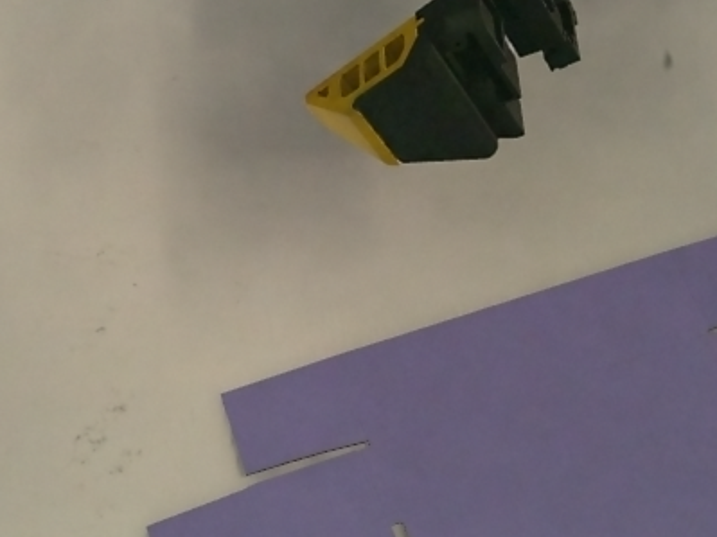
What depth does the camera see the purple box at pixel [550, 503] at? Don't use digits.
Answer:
Five hundred ninety-one millimetres
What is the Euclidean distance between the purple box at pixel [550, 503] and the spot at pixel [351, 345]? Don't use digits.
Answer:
Ninety-eight millimetres
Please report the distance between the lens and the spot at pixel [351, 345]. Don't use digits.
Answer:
Six hundred twenty-three millimetres
